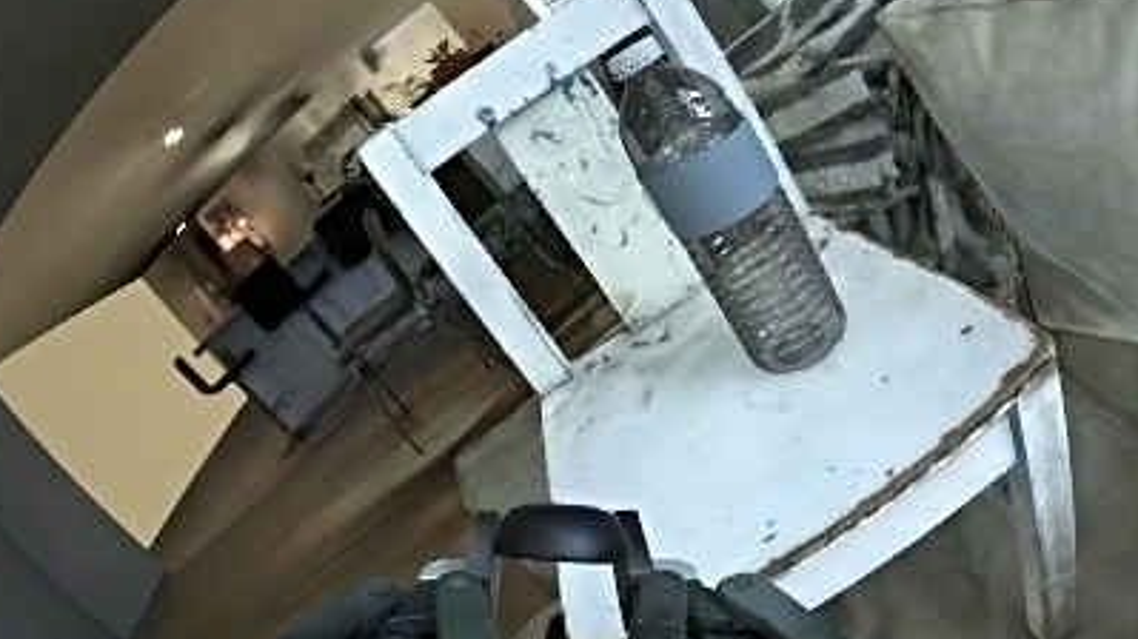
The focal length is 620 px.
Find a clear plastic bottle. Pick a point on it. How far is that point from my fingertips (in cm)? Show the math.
Where the fingertips would meet: pixel (558, 537), depth ≈ 18.6 cm
Clear plastic bottle: pixel (780, 300), depth ≈ 30.5 cm
Forward = object depth - fingertip depth = 30.5 - 18.6 = 11.9 cm
Right of the fingertips ≈ 11.5 cm
Down from the fingertips ≈ -7.4 cm
Total distance = sqrt(forward^2 + right^2 + down^2) = sqrt(11.9^2 + 11.5^2 + (-7.4)^2) = 18.1 cm
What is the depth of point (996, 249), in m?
0.448
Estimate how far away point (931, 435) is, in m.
0.231
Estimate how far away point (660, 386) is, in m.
0.407
